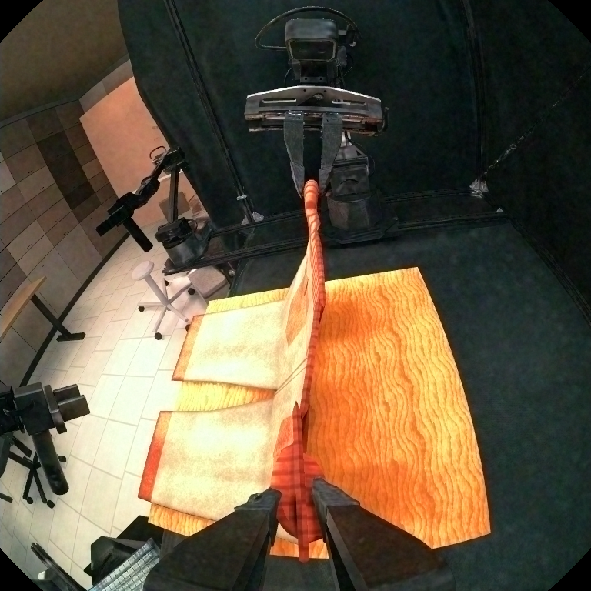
### Tell me the distance from the camera to the cloth at [235, 452]. Tell me briefly.
It's roughly 24.5 cm from the lens.

### Estimate the distance between the camera and the spot at [289, 104]. Tell me briefly.
24.8 cm from the camera.

### Distance to the spot at [353, 221] exceeds distance to the spot at [392, 365] by how much? Tell me briefly.
The gap is 30.8 cm.

### Estimate how far from the lens the spot at [395, 334] is. Tell me briefly.
Its depth is about 30.7 cm.

### Which is the more distant of the spot at [350, 150] and the spot at [422, 535]? Tell me briefly.
The more distant is the spot at [350, 150].

